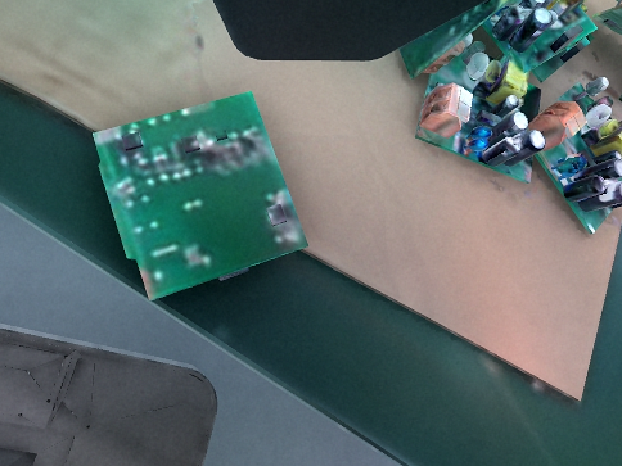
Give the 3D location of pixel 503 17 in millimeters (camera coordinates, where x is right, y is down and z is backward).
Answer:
(67, -76, -155)

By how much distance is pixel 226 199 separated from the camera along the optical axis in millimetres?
118

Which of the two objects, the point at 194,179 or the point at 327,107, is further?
the point at 327,107

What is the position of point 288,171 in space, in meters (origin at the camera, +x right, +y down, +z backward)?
(-0.007, -0.020, -0.140)

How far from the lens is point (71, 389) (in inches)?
21.01

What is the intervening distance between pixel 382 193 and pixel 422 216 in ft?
0.05

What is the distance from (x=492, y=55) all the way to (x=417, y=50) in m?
0.04

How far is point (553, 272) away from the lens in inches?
6.30

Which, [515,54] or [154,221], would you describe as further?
[515,54]

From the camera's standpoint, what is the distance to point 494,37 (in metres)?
0.16

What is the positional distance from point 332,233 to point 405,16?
106 millimetres

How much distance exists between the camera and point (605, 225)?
17.3 centimetres

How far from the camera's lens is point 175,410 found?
1.836ft

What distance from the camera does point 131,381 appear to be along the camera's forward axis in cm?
55.5

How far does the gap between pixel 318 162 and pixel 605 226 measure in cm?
11.8

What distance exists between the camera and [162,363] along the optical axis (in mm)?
569

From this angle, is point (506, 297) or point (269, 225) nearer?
point (269, 225)
